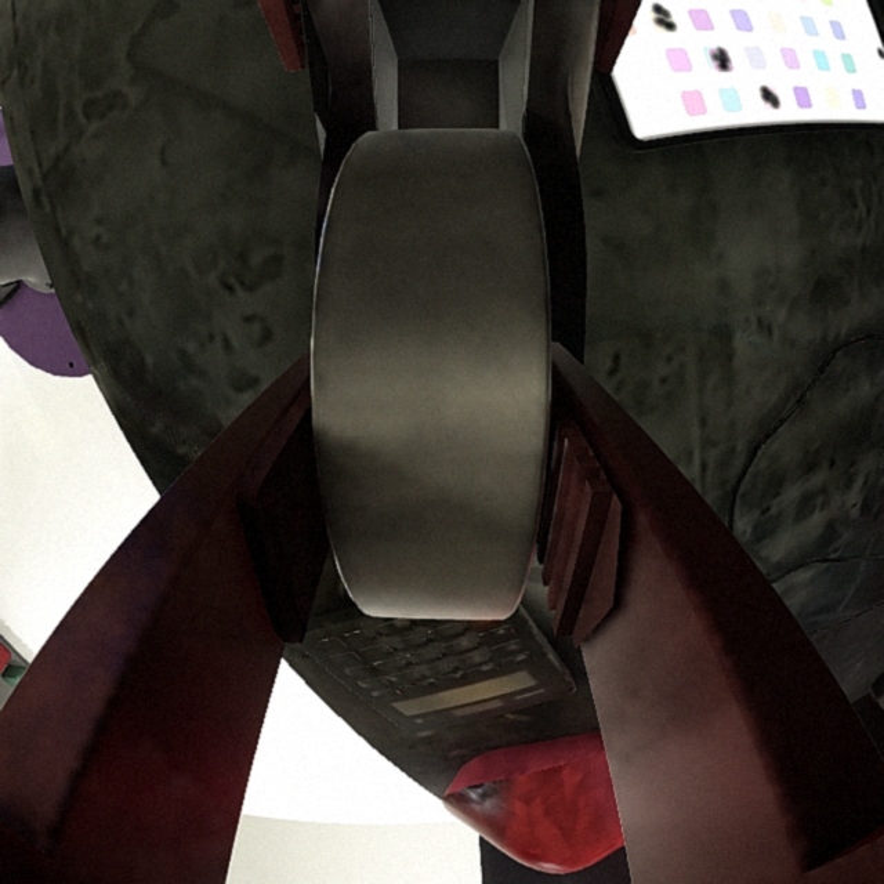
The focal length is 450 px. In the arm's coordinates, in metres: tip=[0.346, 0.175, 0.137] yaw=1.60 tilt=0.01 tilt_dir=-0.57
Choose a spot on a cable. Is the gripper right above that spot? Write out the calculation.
Cable: pixel (741, 478)
Going straight down, the gripper lands at: (440, 320)
Offset right in the picture ≈ 0.149 m
Offset up in the picture ≈ -0.075 m
Picture right, in the arm's axes = (cos(yaw), sin(yaw)) = (cos(1.60), sin(1.60)) = (-0.029, 1.000)
Picture up, in the arm's axes = (-sin(yaw), cos(yaw)) = (-1.000, -0.029)
Move = offset right * picture right + offset up * picture up = 0.149 * (-0.029, 1.000) + (-0.075) * (-1.000, -0.029) = (0.071, 0.151) m
Target = tip + move = (0.346, 0.175) + (0.071, 0.151) = (0.417, 0.326) m
Distance to move = sqrt(0.071^2 + 0.151^2) = 0.167 m
Lined up (within 0.02 m)? 0.167 >= 0.02, so no
